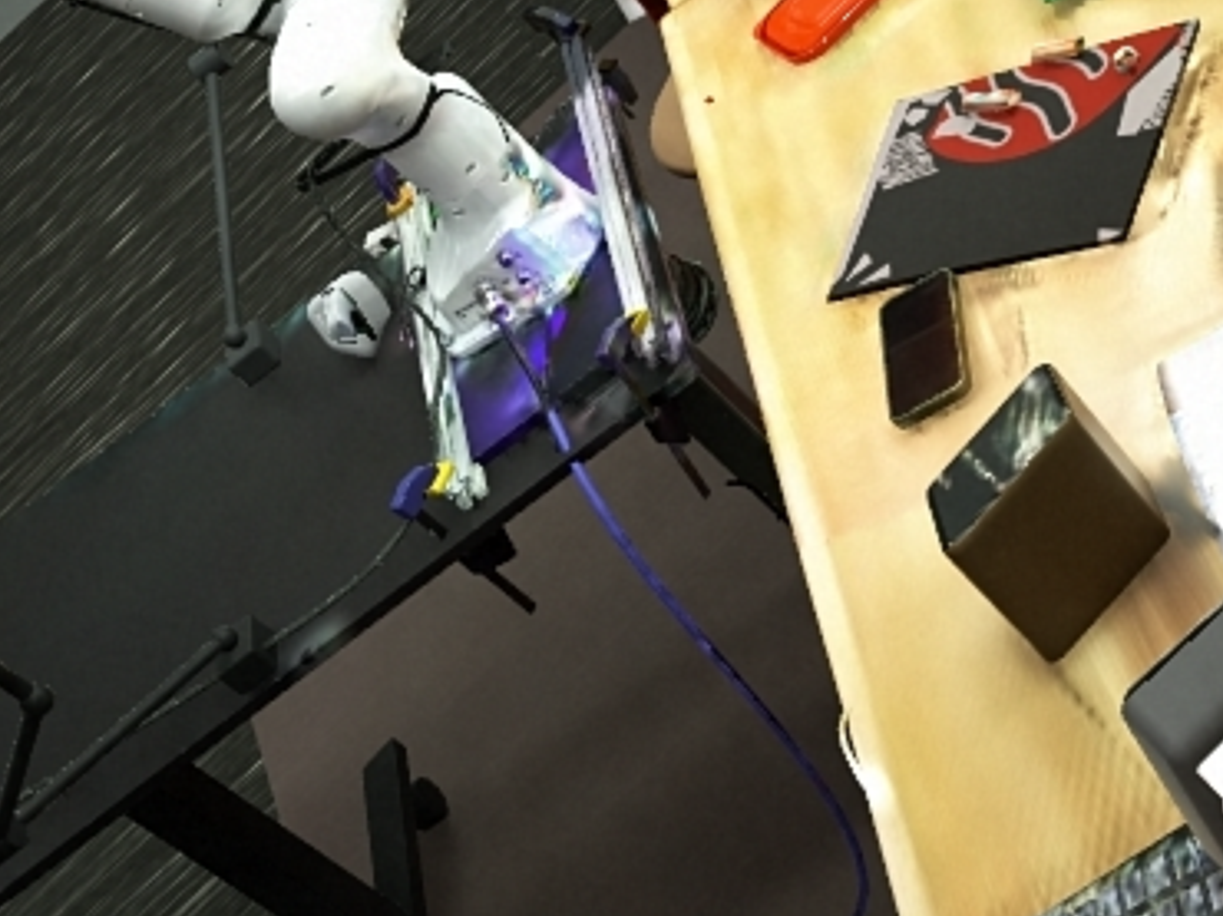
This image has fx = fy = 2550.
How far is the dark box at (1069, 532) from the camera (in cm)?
169.6
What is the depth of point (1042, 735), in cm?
159.5
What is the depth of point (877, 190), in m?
2.09
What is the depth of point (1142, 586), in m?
1.63
